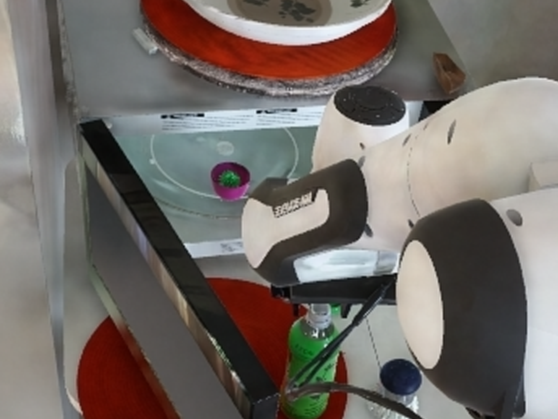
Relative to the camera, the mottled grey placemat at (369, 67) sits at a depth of 53.9 inches.
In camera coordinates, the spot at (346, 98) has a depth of 35.3 inches.
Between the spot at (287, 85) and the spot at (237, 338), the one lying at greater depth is the spot at (287, 85).
